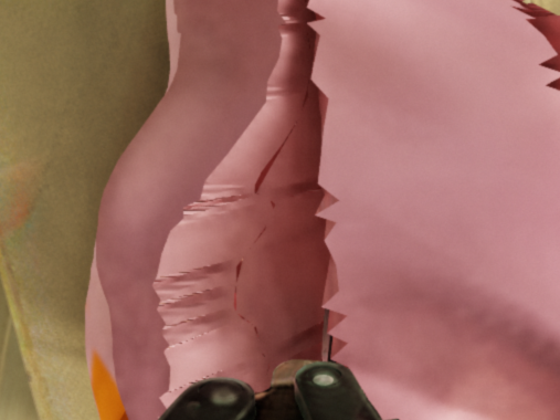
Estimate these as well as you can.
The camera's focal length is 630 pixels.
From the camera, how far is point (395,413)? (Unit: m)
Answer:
Maybe 0.124 meters.
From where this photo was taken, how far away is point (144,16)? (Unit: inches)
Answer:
Close to 8.7 inches.
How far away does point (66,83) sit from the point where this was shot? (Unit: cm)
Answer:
23.0 centimeters or so.
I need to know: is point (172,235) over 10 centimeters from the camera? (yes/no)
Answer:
Yes.
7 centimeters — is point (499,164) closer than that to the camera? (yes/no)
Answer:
No.
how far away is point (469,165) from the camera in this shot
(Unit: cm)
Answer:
12.5 centimeters, roughly.
